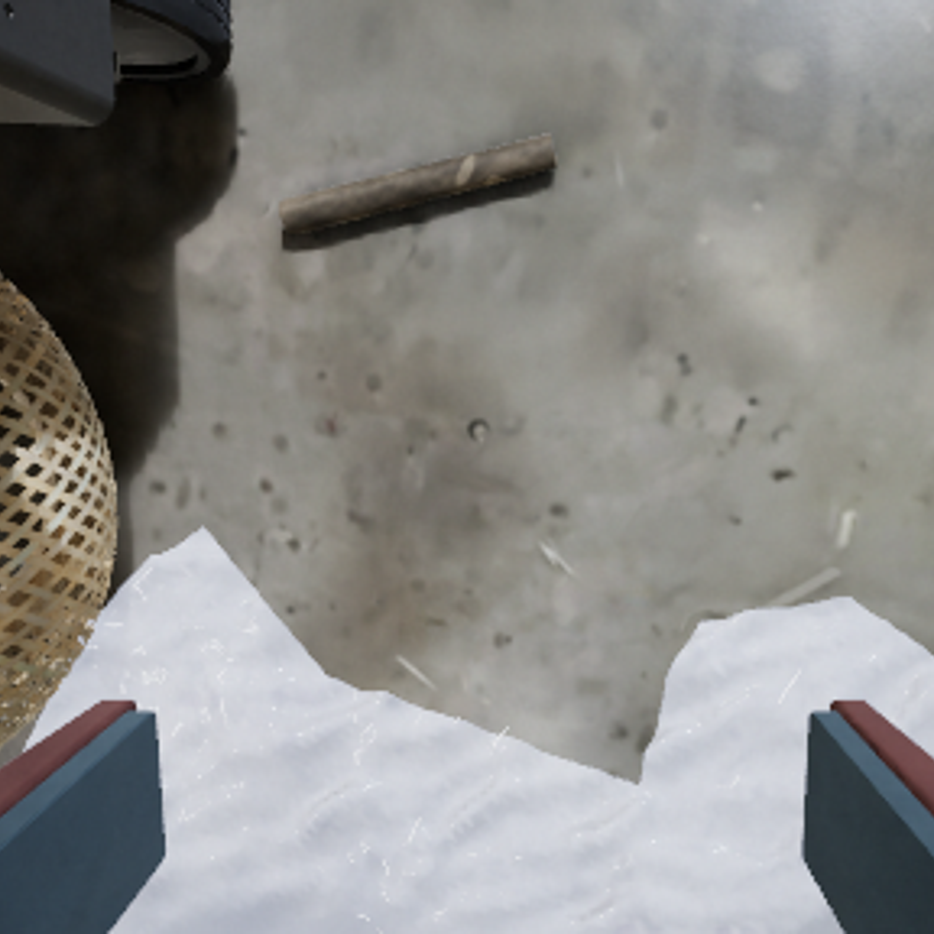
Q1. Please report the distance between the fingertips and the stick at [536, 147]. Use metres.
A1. 0.437m

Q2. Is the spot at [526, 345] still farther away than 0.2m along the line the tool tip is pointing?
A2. yes

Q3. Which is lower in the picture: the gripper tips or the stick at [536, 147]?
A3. the gripper tips

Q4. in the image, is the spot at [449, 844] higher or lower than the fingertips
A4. lower

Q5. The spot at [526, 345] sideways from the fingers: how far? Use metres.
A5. right 0.004m

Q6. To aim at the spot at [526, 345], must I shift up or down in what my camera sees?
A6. up

